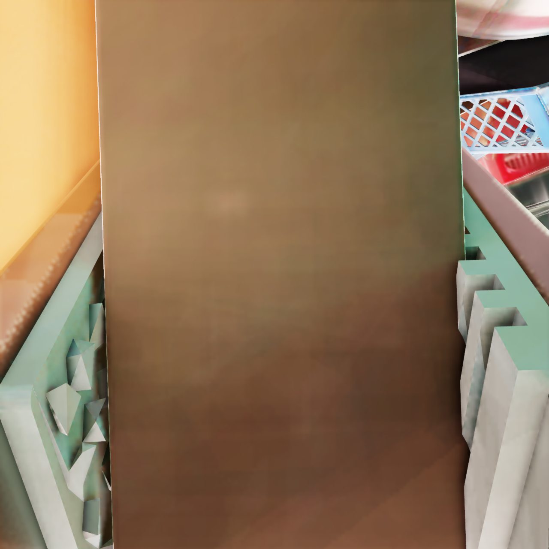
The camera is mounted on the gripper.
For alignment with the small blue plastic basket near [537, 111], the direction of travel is right.
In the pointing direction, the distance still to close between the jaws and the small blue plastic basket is thirty-four centimetres.
